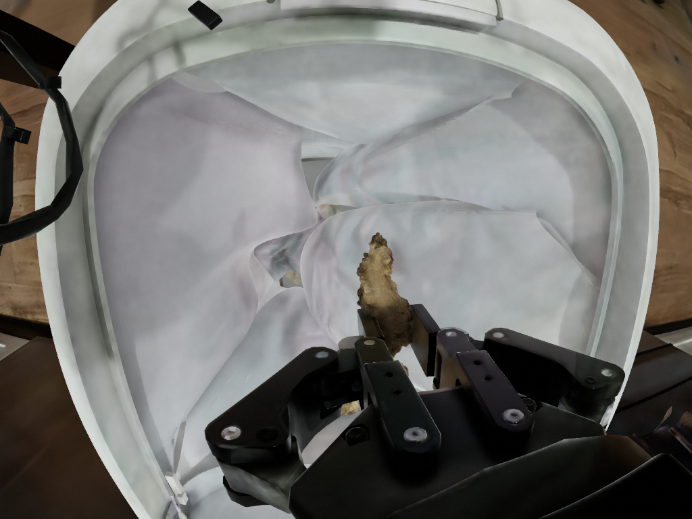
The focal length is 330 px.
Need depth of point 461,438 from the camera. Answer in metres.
Approximately 0.072 m.

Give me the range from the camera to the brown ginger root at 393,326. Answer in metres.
Depth: 0.157 m.

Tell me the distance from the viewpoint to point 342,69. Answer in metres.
I'd say 0.174 m.

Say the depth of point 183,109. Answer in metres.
The depth is 0.164 m.

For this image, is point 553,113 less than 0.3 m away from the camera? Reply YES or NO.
YES.

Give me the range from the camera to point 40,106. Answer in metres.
0.561 m.

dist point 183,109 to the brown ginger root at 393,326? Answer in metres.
My estimate is 0.166 m.

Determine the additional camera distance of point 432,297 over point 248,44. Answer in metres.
My estimate is 0.154 m.

